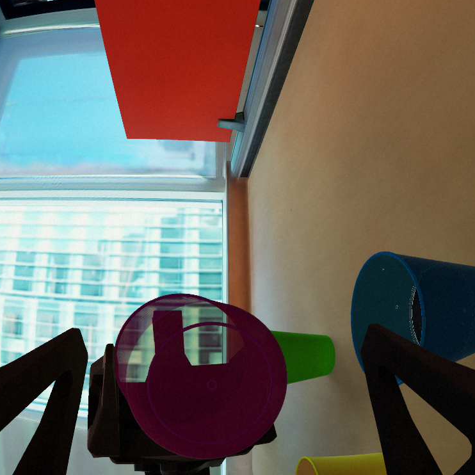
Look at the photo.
- At what distance from the camera does the surface at (x=409, y=112) appear?
[A] 256 mm
[B] 392 mm
- A
- Could you tell me the side and height adjustment to line the gripper up with the surface at (x=439, y=177)?
[A] 169 mm right, 24 mm down
[B] 169 mm left, 24 mm down
[C] 169 mm left, 24 mm up
[D] 169 mm right, 24 mm up
- D
- gripper-frame offset to the surface at (x=448, y=45)?
[A] 173 mm left, 128 mm up, 151 mm forward
[B] 173 mm left, 128 mm down, 151 mm forward
[C] 173 mm right, 128 mm down, 151 mm forward
[D] 173 mm right, 128 mm up, 151 mm forward
- D
